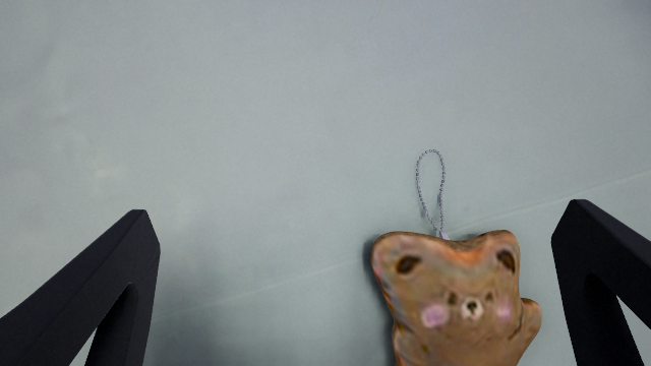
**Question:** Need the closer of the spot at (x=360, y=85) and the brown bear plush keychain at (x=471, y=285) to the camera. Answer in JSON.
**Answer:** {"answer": "brown bear plush keychain at (x=471, y=285)"}

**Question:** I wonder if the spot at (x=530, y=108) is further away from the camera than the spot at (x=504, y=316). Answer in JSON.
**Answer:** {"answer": true}

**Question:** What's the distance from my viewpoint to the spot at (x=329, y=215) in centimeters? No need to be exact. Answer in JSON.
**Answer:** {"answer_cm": 26}

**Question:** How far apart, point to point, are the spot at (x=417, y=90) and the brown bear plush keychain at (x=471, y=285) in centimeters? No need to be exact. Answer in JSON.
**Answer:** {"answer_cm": 11}

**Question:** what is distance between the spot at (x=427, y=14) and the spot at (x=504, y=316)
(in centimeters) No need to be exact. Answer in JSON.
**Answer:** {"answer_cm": 16}

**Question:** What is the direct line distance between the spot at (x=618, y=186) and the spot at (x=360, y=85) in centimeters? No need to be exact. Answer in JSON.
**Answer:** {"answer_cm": 16}

